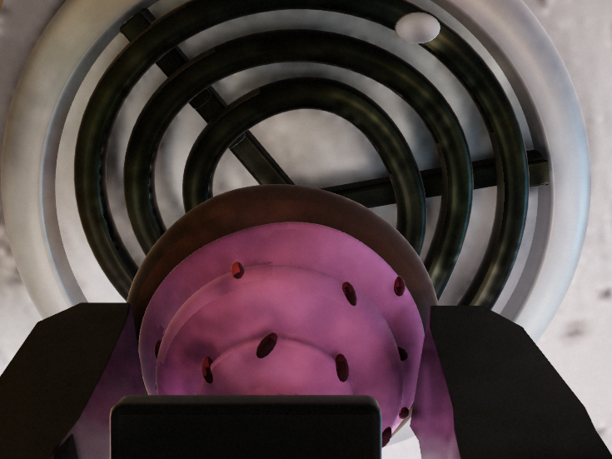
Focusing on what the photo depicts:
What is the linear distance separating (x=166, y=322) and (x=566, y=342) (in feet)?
0.419

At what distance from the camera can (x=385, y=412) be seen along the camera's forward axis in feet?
0.413

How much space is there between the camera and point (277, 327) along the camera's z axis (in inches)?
4.72

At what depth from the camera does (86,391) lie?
109 mm

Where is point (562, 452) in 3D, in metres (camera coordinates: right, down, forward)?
(0.030, 0.026, 0.100)

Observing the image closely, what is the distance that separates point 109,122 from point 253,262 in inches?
2.82

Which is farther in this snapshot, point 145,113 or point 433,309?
point 145,113

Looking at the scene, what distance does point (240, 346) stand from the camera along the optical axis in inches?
4.65

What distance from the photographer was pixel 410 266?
0.135m

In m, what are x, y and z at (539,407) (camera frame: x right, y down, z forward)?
(0.029, 0.022, 0.106)

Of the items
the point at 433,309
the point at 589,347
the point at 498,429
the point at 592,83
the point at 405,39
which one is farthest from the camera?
the point at 589,347

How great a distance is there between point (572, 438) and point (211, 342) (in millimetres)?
49

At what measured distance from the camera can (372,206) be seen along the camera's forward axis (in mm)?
196

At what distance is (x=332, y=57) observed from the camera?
0.178 metres

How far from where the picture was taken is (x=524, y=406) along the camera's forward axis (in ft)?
0.350

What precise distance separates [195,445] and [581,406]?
0.057m

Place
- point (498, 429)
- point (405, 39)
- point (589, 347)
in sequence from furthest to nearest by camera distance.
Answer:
point (589, 347) > point (405, 39) > point (498, 429)

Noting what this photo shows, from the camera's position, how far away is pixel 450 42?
177mm

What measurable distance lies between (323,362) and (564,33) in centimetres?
11.4

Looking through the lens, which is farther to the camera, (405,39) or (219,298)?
(405,39)

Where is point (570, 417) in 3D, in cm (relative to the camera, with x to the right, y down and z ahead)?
(3.2, 2.3, 10.5)

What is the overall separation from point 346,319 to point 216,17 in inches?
3.18
